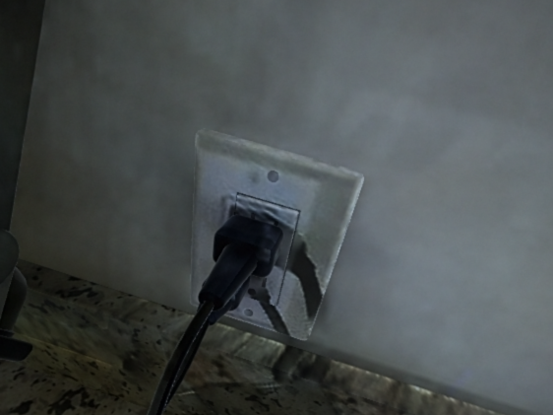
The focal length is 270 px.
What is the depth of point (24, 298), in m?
0.15
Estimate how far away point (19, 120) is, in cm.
9.9
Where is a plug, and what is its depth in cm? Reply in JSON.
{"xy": [249, 243], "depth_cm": 12.0}
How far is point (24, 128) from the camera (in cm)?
10.2
